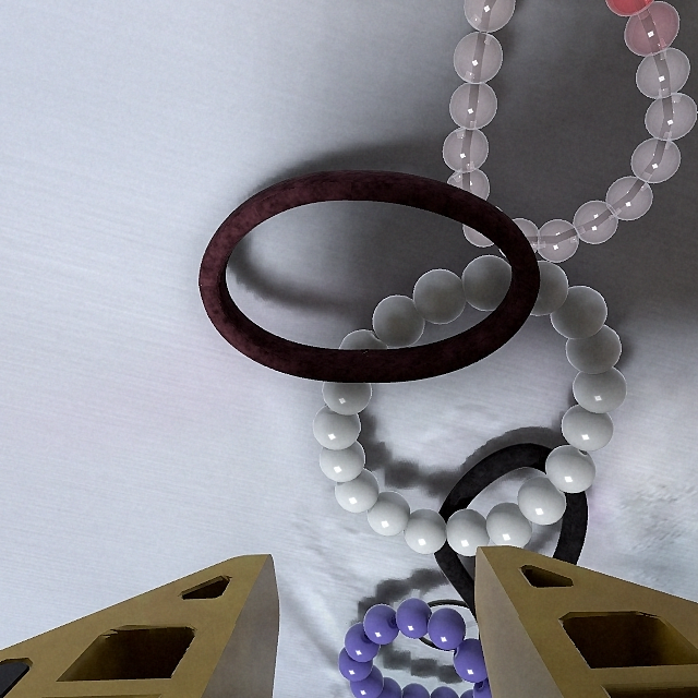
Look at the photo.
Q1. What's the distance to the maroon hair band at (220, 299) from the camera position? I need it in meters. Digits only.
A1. 0.113

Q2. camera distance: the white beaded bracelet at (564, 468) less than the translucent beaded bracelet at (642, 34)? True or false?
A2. false

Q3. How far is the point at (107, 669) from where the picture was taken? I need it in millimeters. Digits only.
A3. 71

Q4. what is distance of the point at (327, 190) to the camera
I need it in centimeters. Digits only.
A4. 10.1

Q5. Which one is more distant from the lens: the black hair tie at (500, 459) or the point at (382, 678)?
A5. point at (382, 678)

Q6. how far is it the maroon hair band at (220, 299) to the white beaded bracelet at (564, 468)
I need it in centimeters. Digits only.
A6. 7.7

